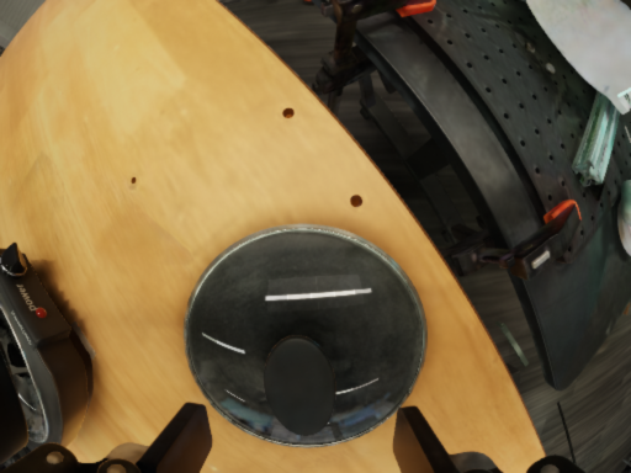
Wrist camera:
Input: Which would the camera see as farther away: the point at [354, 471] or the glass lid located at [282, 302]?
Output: the point at [354, 471]
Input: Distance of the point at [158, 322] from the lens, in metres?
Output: ~0.182m
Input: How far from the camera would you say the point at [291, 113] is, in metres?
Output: ~0.191m
